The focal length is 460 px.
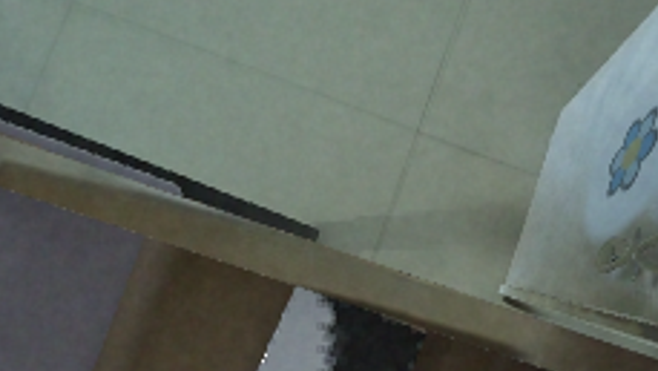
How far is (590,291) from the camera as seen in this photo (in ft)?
0.971

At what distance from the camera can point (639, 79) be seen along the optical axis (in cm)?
36.5

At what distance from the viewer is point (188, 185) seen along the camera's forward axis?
0.374 m

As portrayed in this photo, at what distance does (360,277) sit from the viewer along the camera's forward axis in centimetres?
13.4

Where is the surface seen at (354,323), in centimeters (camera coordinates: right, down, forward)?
(1.4, 6.0, 19.4)

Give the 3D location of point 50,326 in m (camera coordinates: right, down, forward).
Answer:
(-0.095, 0.055, 0.201)

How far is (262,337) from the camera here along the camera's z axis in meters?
0.218

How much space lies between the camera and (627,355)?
4.46 inches

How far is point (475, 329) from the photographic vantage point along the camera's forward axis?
12.4 centimetres

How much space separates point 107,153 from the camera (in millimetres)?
291

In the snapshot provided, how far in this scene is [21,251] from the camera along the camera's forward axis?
7.16 inches

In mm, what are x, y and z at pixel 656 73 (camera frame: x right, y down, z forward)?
(265, -91, 329)
